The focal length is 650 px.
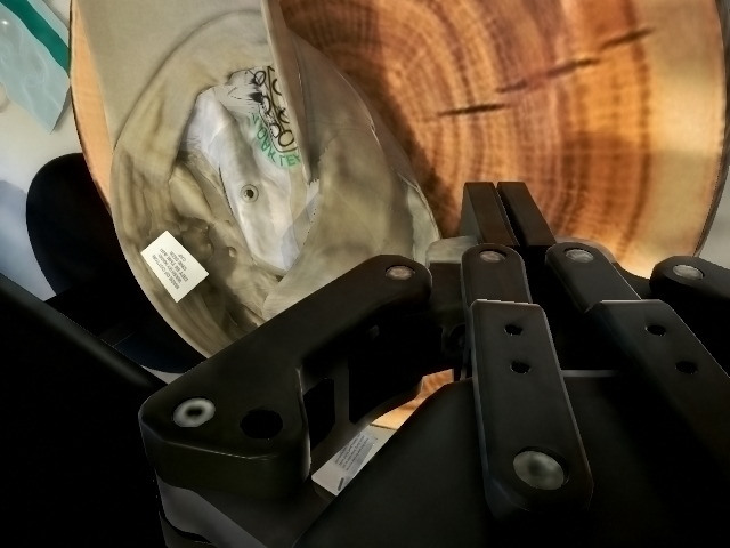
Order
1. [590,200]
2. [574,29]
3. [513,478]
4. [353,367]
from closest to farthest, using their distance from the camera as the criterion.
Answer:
[513,478] → [353,367] → [574,29] → [590,200]

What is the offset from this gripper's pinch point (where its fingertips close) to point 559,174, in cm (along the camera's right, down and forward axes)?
(4.7, -2.6, 9.6)

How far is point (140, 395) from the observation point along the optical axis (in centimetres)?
39.5

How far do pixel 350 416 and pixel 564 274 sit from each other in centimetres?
4.7

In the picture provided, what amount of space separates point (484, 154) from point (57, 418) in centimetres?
27.9

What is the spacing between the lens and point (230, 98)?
31.8 centimetres

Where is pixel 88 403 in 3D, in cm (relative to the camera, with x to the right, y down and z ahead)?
(-16.3, 7.6, 38.3)

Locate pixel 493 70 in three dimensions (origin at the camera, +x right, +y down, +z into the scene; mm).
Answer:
(51, -81, 258)

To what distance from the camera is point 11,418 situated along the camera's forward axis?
36.3cm

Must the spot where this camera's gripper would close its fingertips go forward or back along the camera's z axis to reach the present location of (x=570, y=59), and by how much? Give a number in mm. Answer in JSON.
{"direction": "forward", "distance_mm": 76}

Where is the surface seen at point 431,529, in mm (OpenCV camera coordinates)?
(8, 29, 74)

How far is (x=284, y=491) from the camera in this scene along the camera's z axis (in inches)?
3.33

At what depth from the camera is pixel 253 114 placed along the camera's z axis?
12.27 inches

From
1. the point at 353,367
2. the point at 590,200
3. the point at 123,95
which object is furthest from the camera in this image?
the point at 123,95

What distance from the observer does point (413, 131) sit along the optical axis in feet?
0.93

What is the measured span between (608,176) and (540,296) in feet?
0.49

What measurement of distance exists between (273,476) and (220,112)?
0.863 feet

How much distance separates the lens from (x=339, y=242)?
242mm

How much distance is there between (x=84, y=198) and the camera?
1.625ft

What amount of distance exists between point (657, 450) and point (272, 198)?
242mm

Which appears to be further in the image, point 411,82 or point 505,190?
point 411,82

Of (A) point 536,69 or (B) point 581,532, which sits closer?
(B) point 581,532

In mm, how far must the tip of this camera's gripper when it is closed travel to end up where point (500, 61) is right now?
113

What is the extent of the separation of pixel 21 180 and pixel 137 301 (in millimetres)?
150

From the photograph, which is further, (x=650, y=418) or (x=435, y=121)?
(x=435, y=121)

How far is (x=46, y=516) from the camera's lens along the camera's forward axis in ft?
1.08

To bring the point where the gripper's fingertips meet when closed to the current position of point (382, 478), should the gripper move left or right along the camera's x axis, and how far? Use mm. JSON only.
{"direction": "left", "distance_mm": 30}
